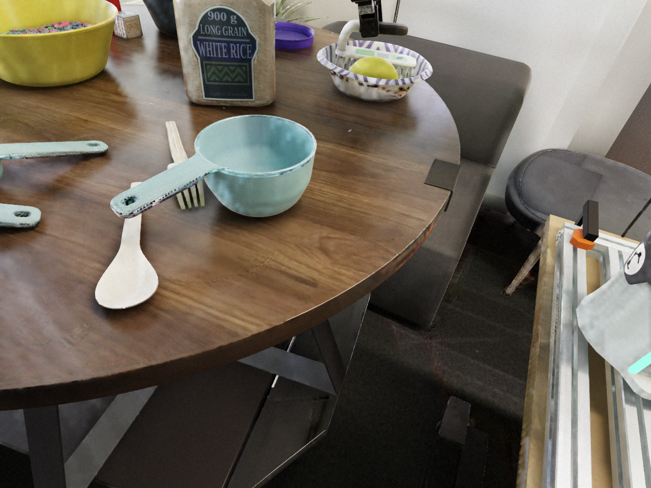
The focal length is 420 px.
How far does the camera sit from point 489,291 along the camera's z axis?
5.863 feet

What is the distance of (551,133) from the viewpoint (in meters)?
1.880

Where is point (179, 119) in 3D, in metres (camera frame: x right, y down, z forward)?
(-0.159, -0.136, 0.454)

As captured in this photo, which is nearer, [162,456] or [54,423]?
[54,423]

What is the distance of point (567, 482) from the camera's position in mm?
407

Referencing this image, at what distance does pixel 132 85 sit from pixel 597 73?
1.837 meters

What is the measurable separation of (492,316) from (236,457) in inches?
52.09

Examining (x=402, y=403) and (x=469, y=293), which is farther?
(x=469, y=293)

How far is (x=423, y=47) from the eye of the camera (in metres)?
1.768

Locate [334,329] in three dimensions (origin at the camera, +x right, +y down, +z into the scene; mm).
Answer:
(18, 169, 828)

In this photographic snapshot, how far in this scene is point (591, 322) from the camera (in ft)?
1.689

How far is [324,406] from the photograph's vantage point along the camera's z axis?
709mm

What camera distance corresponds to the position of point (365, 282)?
0.304m

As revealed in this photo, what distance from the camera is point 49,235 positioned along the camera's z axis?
30.7 centimetres

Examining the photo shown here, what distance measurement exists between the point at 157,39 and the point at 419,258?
989 mm

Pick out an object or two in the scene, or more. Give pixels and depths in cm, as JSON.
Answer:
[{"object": "medium teal measuring cup", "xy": [8, 214], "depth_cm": 30.2}, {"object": "small teal measuring cup", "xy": [87, 147], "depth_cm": 37.7}, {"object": "purple jar lid", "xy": [298, 35], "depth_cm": 69.7}, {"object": "large teal measuring cup", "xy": [253, 155], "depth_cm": 37.2}, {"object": "cream utensil", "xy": [126, 282], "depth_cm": 27.7}]

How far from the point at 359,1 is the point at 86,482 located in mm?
732

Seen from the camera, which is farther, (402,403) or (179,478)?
(402,403)
